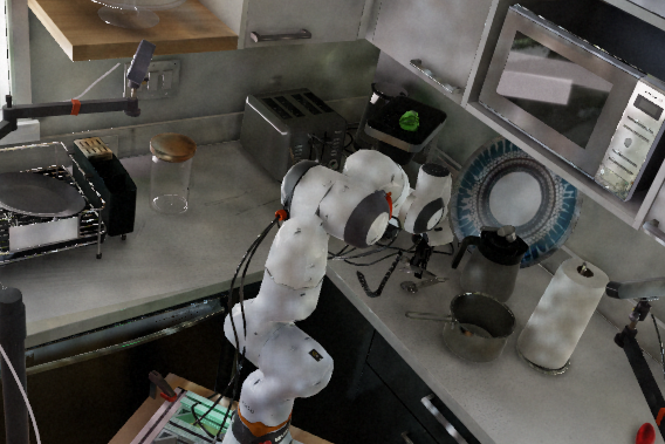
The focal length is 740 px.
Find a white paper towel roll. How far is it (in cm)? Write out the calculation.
Pixel: (556, 335)
Opposite edges: (534, 363), (592, 263)
Apparent size = sqrt((592 - 534)^2 + (363 - 263)^2) = 116 px
Real size: about 29.6 cm
Depth = focal length * real size / apparent size = 740 * 29.6 / 116 = 188.8 cm
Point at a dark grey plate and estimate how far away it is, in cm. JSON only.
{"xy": [52, 202], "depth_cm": 183.1}
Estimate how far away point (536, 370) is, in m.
1.90
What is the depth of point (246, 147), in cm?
245.5
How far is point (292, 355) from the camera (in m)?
1.42
